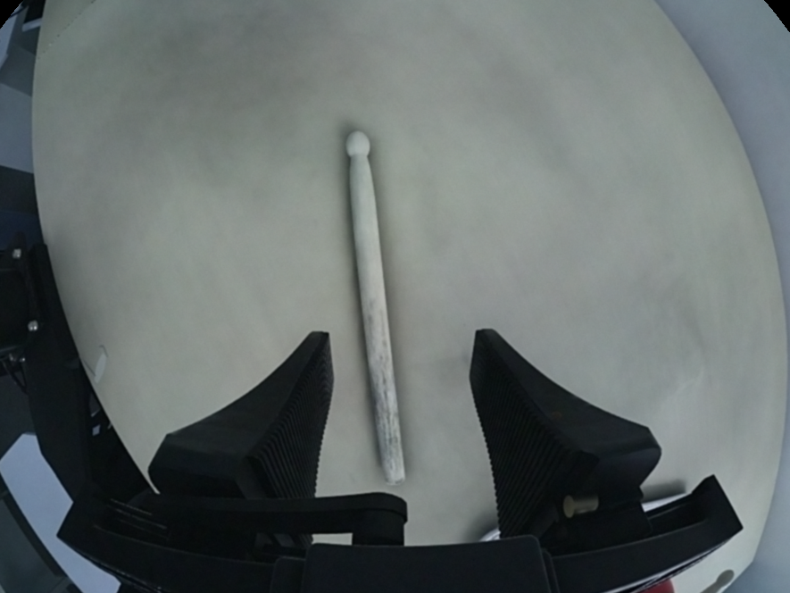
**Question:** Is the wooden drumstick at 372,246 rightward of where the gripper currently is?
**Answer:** no

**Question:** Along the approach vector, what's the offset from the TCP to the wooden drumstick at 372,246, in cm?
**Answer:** 8.7 cm

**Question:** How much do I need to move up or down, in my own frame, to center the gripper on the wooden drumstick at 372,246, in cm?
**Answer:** up 1.0 cm

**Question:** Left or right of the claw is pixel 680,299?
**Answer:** right

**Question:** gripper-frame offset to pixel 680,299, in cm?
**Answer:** right 23.5 cm, down 2.2 cm and forward 9.0 cm

